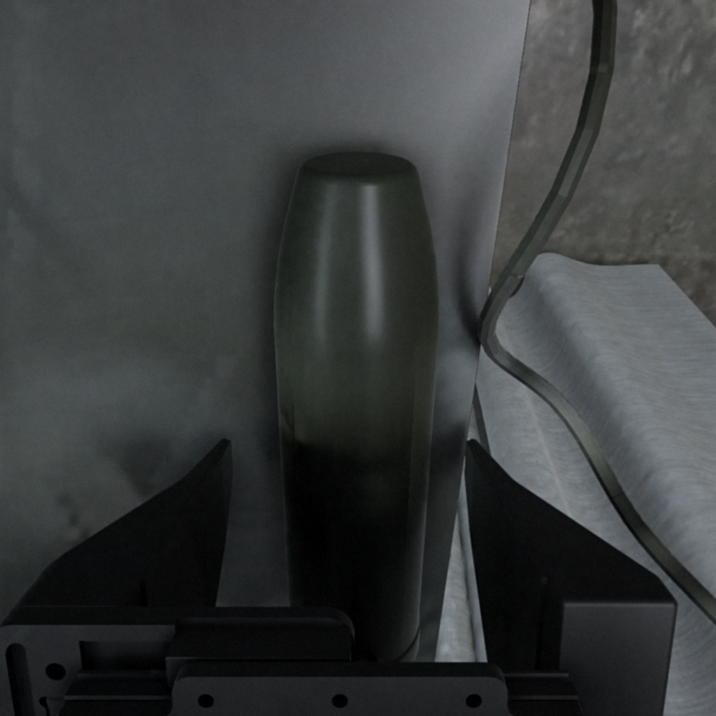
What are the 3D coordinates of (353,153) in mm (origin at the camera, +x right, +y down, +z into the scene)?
(-1, -45, 149)

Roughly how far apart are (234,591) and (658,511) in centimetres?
55.2

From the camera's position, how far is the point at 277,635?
0.364 ft

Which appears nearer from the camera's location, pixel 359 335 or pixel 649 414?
pixel 359 335

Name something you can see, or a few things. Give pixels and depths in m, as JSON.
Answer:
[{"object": "dark cylinder", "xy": [334, 503], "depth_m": 0.161}]

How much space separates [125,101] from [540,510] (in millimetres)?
131

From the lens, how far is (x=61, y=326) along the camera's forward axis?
7.21 inches

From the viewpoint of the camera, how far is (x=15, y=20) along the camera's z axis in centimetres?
14.6

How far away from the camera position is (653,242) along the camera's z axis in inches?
45.74

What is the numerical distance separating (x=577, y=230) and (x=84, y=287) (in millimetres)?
1093

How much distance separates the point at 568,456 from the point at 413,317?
72.3cm

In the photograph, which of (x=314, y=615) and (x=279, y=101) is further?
(x=279, y=101)

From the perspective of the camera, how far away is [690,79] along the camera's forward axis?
3.404 ft

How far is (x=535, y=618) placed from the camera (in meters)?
0.130

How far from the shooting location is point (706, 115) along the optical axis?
106.2cm

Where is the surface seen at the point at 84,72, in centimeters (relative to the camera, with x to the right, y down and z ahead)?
(-6.1, -6.4, 15.1)

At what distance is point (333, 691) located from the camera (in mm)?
101
